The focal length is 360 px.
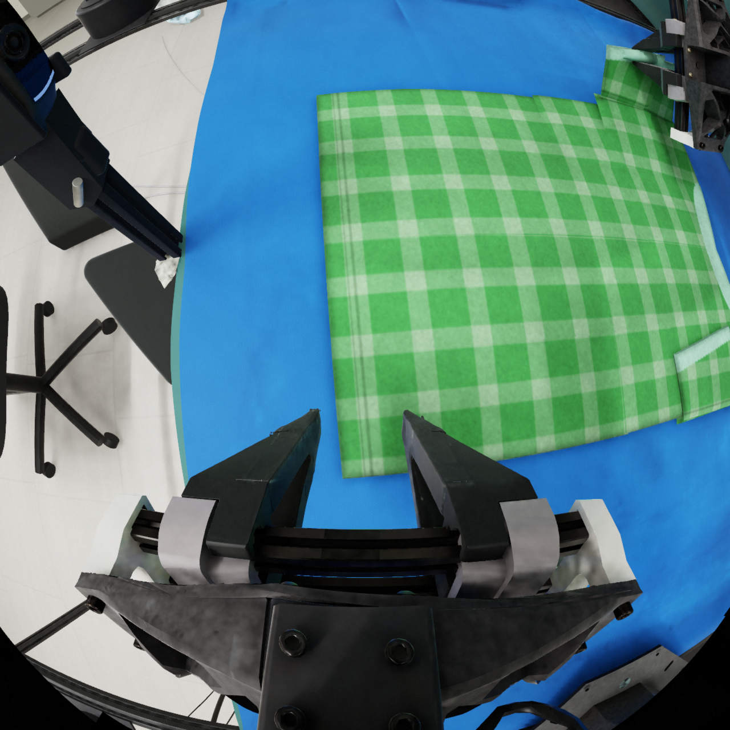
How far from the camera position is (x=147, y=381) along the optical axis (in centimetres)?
97.2

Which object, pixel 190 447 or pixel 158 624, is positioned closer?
pixel 158 624

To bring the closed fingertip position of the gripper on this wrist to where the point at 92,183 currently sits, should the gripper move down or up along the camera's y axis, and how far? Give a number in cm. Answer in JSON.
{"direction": "up", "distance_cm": 11.7}

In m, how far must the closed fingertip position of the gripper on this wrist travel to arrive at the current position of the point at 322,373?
0.08

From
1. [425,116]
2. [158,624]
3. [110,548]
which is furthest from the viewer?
[425,116]

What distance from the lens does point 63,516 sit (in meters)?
0.92

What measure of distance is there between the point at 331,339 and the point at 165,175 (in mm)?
1270

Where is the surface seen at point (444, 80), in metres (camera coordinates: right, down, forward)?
(0.076, -0.271, 0.265)

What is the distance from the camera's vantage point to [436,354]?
232 mm

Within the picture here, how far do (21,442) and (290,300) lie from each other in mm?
1516

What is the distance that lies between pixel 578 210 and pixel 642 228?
75mm

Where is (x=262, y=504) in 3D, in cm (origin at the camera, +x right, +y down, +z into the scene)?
(-2.6, 3.5, 8.5)

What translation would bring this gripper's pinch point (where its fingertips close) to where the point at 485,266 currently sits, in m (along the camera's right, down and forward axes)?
(0.087, -0.092, 0.074)

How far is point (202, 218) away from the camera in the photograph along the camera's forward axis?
24.9 cm

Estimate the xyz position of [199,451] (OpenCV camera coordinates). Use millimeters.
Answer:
(-115, 60, 230)

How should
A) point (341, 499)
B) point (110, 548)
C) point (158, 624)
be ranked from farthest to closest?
point (341, 499) → point (110, 548) → point (158, 624)

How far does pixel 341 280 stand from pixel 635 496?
0.29 meters

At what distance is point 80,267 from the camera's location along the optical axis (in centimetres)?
101.7

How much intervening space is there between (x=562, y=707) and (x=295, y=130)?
530 millimetres

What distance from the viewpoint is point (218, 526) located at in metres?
0.08

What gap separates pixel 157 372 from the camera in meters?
0.97

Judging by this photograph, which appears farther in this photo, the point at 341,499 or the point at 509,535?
the point at 341,499

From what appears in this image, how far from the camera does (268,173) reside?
25.3 cm

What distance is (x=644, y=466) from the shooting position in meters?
0.23

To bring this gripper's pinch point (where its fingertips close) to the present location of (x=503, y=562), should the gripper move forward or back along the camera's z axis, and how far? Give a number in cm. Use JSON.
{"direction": "back", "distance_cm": 9.1}

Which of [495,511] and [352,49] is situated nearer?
[495,511]

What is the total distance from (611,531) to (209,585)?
102 millimetres
